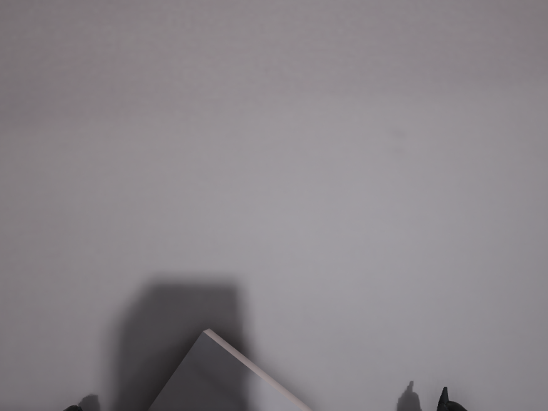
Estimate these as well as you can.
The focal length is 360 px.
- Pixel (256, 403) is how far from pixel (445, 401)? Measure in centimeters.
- 4.8cm
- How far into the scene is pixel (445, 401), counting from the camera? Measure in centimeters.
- 9.2cm
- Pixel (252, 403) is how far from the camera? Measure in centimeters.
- 9.6cm
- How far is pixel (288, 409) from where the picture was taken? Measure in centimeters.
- 9.6cm
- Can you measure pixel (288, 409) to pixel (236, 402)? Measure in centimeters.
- 1.4cm
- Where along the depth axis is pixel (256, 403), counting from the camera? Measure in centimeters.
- 9.6cm
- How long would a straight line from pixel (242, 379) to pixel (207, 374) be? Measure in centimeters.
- 1.0cm
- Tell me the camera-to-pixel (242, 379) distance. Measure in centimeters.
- 9.8cm
